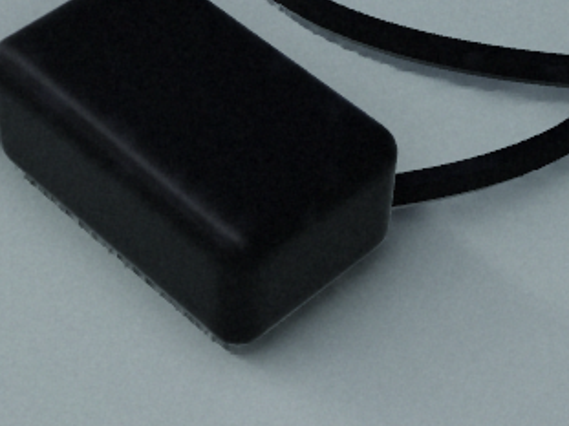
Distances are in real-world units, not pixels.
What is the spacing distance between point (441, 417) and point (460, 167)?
0.036 meters

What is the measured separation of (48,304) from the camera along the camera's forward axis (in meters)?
0.203

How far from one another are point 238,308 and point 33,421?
29 mm

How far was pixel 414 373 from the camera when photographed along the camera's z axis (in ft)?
0.648

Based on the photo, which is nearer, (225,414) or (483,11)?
(225,414)

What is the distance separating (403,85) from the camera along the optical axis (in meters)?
0.232

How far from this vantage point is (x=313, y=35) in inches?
9.38

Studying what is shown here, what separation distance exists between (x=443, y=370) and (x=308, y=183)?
31 mm

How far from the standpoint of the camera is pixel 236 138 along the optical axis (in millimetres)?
193

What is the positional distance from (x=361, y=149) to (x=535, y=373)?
0.119ft

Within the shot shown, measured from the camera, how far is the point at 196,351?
0.652 ft

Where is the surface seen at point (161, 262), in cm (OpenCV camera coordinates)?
(-1.5, 0.6, 19.6)

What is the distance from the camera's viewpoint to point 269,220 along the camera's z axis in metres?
0.185

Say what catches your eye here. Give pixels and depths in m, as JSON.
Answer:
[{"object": "black charger", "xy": [264, 169], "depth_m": 0.189}]

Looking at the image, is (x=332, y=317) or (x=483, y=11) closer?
(x=332, y=317)

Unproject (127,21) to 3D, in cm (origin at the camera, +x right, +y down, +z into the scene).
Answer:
(-2.1, -2.5, 20.6)

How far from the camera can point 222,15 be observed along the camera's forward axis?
20.8cm
